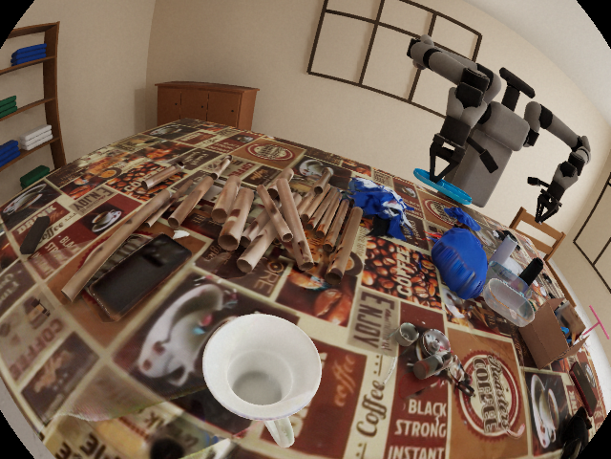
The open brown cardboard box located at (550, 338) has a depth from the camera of two hundred seventy-seven millimetres.
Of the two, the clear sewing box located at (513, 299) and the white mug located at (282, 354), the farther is the clear sewing box.
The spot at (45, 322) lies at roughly one hundred eighty-eight millimetres from the camera.
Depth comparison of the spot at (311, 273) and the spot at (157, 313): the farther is the spot at (311, 273).
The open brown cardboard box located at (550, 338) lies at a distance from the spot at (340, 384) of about four hundred fifty-two millimetres.
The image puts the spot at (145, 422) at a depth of one hundred sixty-four millimetres.
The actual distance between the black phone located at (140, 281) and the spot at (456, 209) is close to nine hundred seven millimetres.
